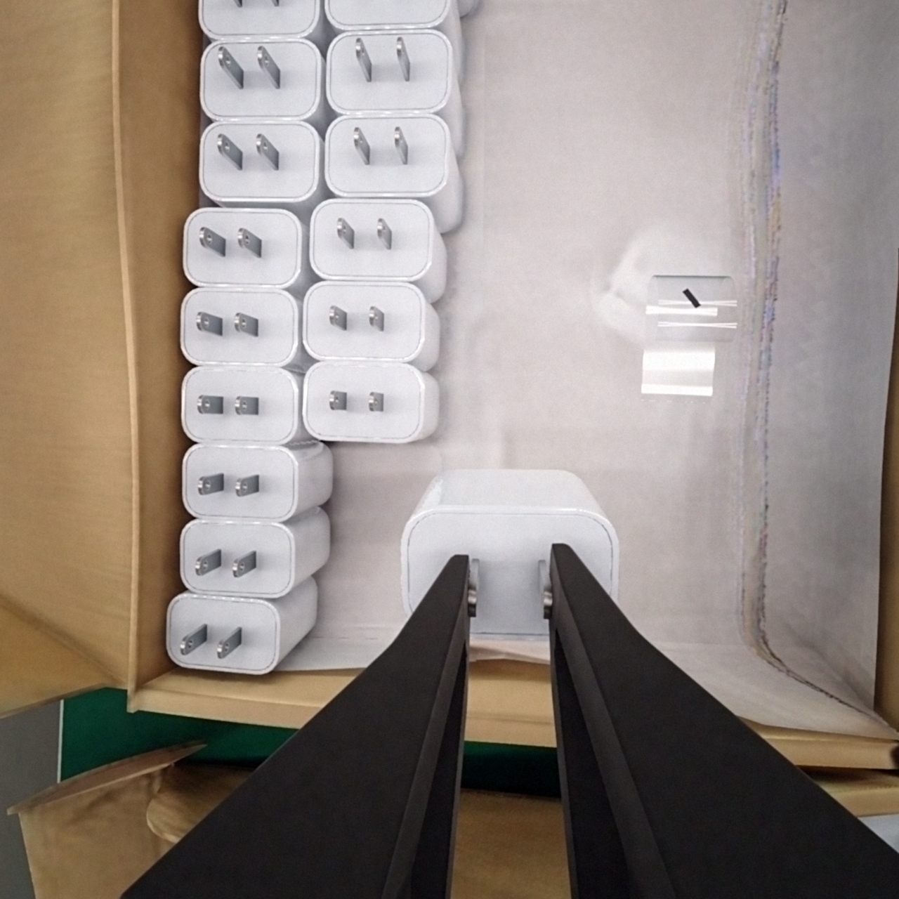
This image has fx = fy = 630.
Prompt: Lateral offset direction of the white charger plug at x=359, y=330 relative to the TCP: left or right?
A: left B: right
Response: A

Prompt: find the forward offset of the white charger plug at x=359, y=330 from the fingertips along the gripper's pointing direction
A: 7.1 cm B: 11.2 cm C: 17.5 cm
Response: B

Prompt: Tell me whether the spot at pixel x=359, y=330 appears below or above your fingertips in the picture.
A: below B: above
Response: B

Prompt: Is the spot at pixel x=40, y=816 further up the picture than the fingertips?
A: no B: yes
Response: A

